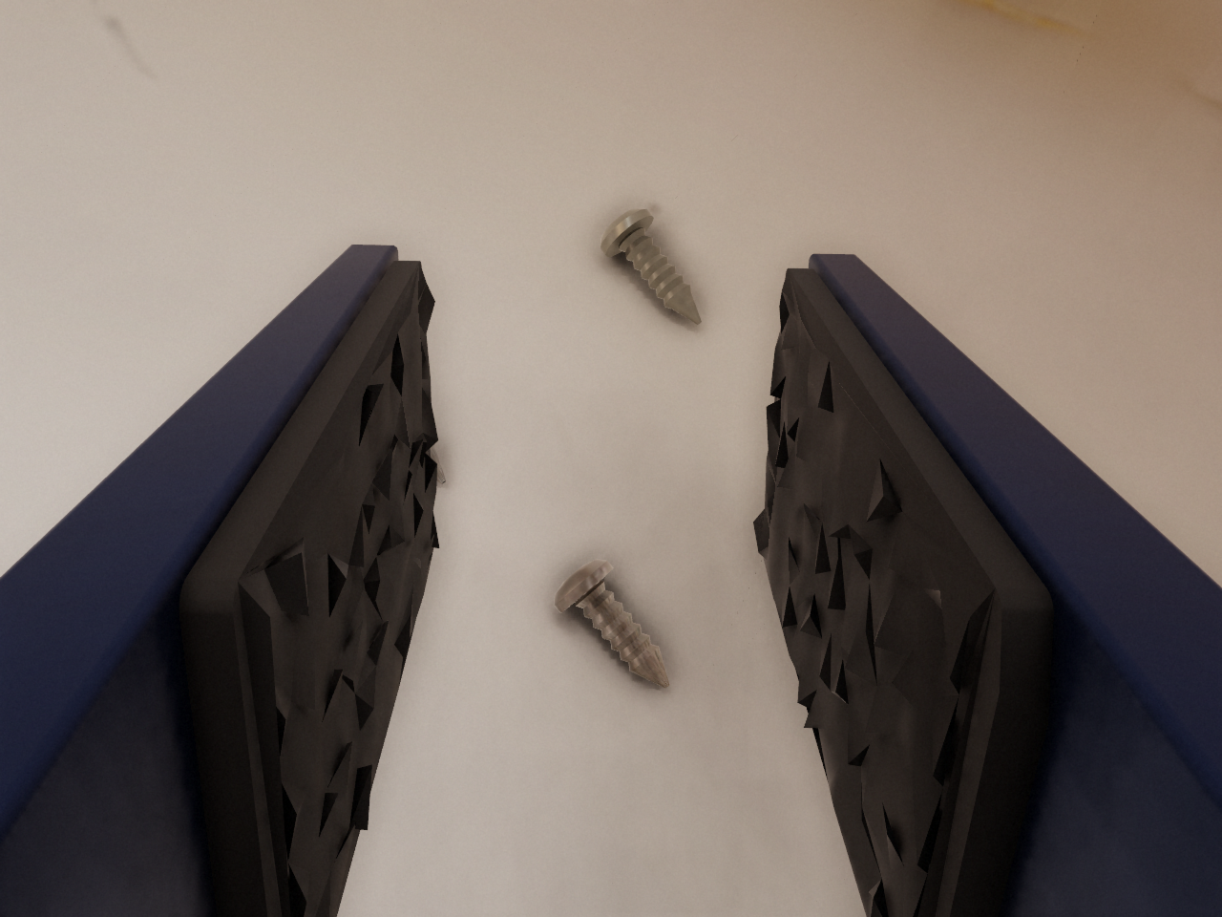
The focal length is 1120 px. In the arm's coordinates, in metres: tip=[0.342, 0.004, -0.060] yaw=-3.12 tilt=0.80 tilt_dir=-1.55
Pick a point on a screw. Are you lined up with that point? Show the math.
Screw: at (572, 591)
Going straight down, the gripper lands at: (595, 523)
Error right in the image ≈ -0.002 m
Error up in the image ≈ -0.009 m
Image right, in the arm's axes = (cos(yaw), sin(yaw)) = (cos(-3.12), sin(-3.12)) = (-1.000, -0.022)
Image up, in the arm's axes = (-sin(yaw), cos(yaw)) = (0.022, -1.000)
Move = error right · image right + error up · image up = -0.002 · (-1.000, -0.022) + (-0.009) · (0.022, -1.000) = (0.002, 0.009) m
Goal = tip + move = (0.342, 0.004) + (0.002, 0.009) = (0.344, 0.013) m
Distance to move = √(0.002² + 0.009²) = 0.009 m
Lined up (within 0.02 m)? 0.009 < 0.02, so yes
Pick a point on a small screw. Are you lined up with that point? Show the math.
Small screw: at (628, 227)
Going straight down, the gripper lands at: (595, 523)
Error right in the image ≈ 0.003 m
Error up in the image ≈ 0.032 m
Image right, in the arm's axes = (cos(yaw), sin(yaw)) = (cos(-3.12), sin(-3.12)) = (-1.000, -0.022)
Image up, in the arm's axes = (-sin(yaw), cos(yaw)) = (0.022, -1.000)
Move = error right · image right + error up · image up = 0.003 · (-1.000, -0.022) + 0.032 · (0.022, -1.000) = (-0.002, -0.032) m
Goal = tip + move = (0.342, 0.004) + (-0.002, -0.032) = (0.340, -0.028) m
Distance to move = √((-0.002)² + (-0.032)²) = 0.032 m
Lined up (within 0.02 m)? 0.032 ≥ 0.02, so no
